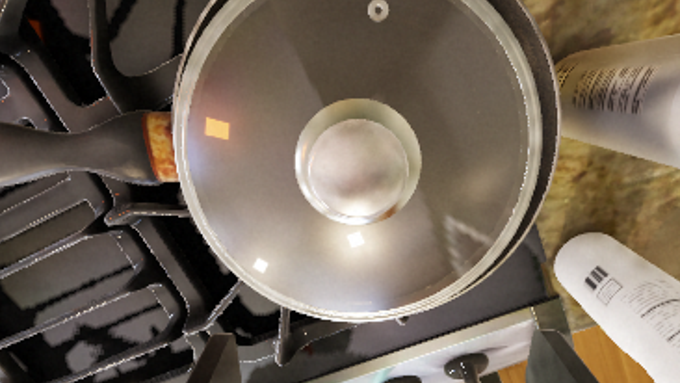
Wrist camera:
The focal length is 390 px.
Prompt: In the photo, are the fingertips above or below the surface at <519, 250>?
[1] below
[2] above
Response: 1

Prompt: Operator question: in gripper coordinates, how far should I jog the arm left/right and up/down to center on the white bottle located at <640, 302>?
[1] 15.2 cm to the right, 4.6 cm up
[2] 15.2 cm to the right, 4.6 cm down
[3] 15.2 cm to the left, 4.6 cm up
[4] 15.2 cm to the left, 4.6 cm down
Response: 2

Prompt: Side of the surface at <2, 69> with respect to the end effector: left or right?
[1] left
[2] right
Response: 1

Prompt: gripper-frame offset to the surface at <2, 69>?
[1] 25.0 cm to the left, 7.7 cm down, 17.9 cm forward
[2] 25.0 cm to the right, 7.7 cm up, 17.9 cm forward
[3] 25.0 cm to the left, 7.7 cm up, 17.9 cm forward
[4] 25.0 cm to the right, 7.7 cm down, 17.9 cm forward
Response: 3

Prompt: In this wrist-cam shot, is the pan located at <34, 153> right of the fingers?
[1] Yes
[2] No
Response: 2

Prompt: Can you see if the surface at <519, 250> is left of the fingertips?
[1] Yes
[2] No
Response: 2

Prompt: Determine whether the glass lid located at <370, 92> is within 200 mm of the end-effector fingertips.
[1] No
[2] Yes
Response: 2

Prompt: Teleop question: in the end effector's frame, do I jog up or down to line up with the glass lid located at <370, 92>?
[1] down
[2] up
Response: 2

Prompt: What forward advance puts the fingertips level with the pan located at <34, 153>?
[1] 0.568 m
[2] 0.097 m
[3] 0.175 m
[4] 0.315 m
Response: 2

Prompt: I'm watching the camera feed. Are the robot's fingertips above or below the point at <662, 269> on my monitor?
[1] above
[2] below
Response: 2

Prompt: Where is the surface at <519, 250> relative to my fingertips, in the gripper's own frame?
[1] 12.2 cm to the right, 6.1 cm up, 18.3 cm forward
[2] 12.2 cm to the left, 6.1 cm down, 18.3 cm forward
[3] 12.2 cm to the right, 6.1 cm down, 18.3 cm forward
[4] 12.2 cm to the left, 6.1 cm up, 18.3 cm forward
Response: 3

